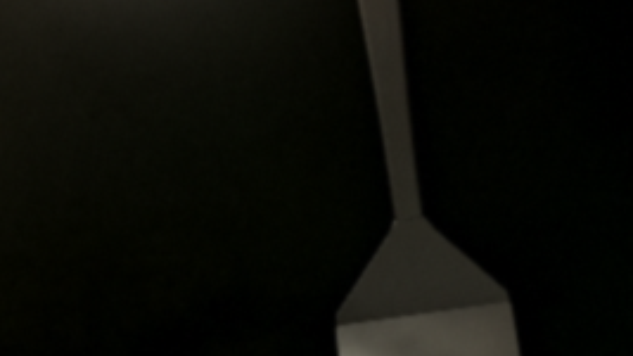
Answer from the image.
What is the depth value of the silver spatula at (416, 290)? Report lengths in centimetres.
About 21.0 cm
distance camera point (328, 274)
Report lengths in centimetres.
About 21.4 cm
What distance separates point (307, 34) from the camera? Report lengths in centimetres.
About 20.1 cm
